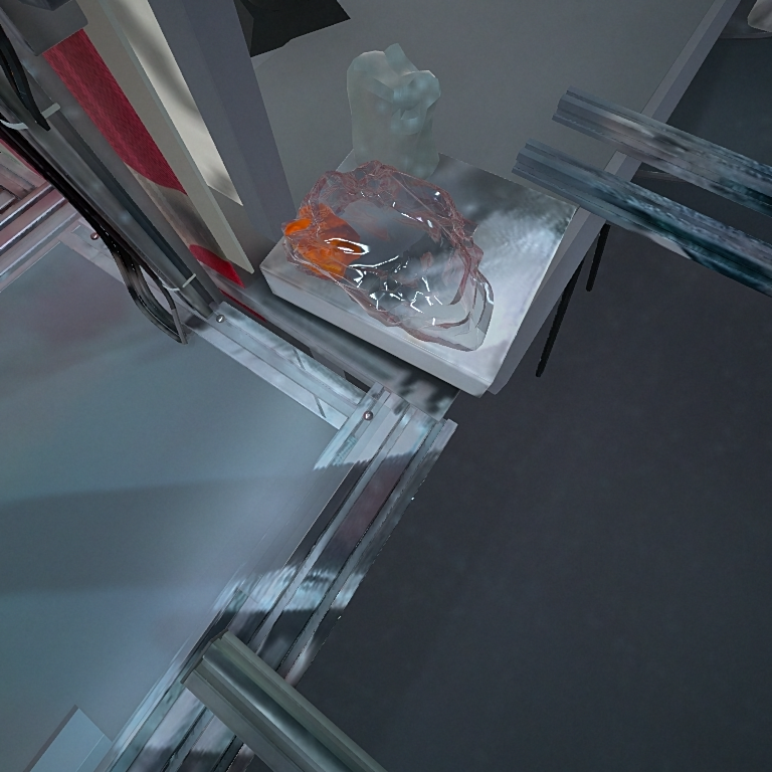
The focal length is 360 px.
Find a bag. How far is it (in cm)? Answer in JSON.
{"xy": [375, 229], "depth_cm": 28.4}
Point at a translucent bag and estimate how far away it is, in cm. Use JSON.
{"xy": [385, 88], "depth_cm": 28.9}
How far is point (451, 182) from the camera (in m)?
0.37
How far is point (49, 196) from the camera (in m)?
0.43
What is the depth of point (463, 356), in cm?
30.7
